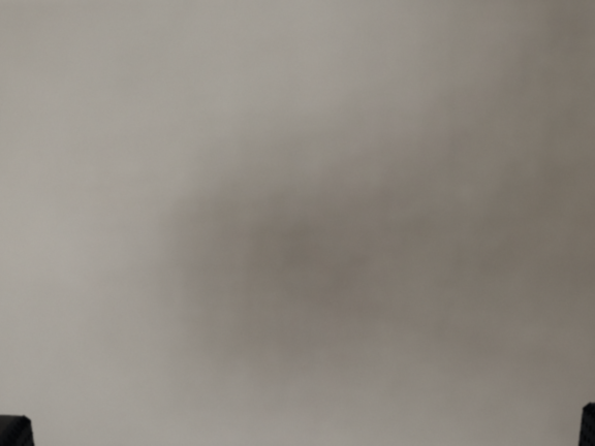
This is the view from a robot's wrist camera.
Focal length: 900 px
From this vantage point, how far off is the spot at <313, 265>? 21.3 cm.
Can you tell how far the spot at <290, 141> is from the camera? 20.8 cm.
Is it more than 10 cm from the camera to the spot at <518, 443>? Yep.
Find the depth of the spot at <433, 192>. 21.1 cm.
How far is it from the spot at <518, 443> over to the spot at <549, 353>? 2.4 cm.
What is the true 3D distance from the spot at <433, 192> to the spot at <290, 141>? 3.5 cm.
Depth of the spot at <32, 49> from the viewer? 20.4 cm.
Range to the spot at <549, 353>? 21.8 cm.
